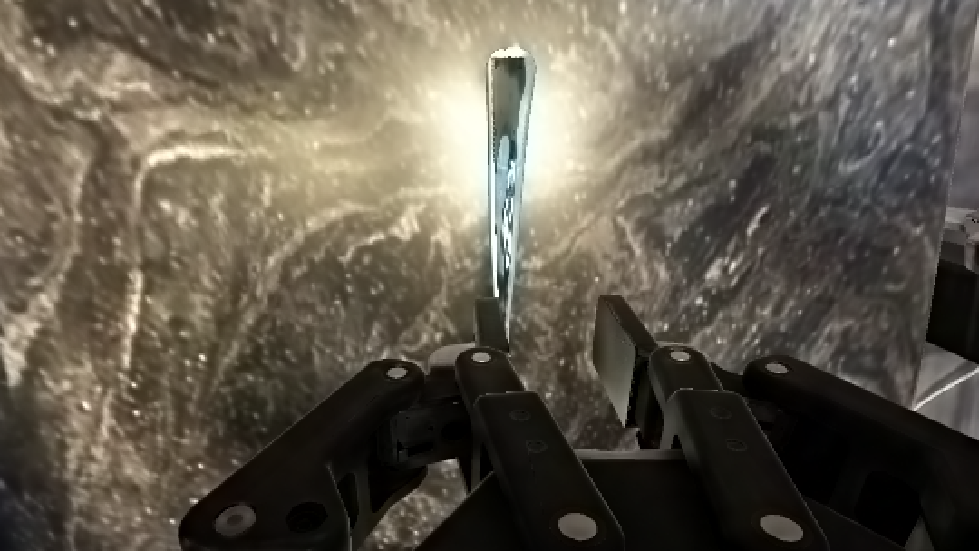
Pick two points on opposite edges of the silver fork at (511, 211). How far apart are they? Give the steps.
Physical span: about 9.0 cm
Edges: (511, 49), (511, 318)
Span in the image = 318 - 49 = 269 px
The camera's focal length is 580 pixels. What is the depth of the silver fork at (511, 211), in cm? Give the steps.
Depth = focal length * physical span / span in the image = 580 * 9.0 / 269 = 19.4 cm
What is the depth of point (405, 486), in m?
0.123
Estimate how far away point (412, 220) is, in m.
0.210
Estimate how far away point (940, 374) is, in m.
1.233
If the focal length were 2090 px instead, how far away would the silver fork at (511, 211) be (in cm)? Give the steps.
Depth = focal length * physical span / span in the image = 2090 * 9.0 / 269 = 69.9 cm
